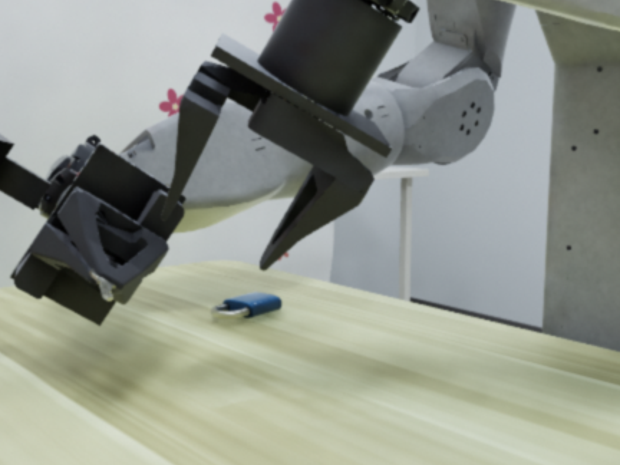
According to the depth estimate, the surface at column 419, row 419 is 405 mm from the camera.
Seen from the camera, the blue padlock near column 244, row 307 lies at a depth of 611 mm.
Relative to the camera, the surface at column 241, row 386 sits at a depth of 455 mm.
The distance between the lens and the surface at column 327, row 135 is 391 mm.
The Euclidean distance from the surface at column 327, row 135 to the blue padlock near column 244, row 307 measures 253 mm.
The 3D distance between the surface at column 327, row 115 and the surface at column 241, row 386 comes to 173 mm.
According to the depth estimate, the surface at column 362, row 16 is 373 mm from the camera.
